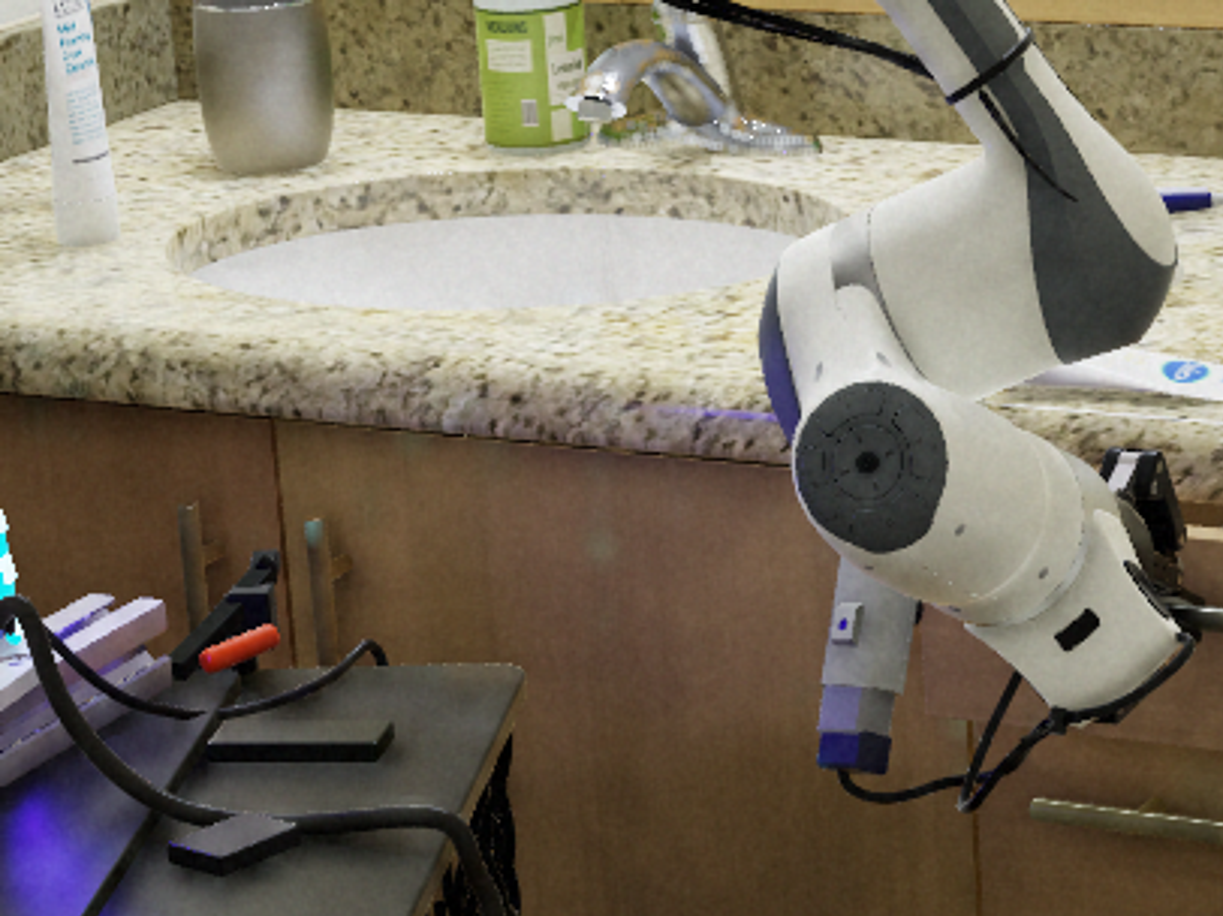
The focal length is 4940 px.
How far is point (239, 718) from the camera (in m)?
2.42
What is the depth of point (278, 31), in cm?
304.7
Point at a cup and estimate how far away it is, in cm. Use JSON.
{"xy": [254, 103], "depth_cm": 305.7}
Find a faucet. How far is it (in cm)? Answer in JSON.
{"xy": [685, 58], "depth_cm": 300.6}
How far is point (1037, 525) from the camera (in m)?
2.11
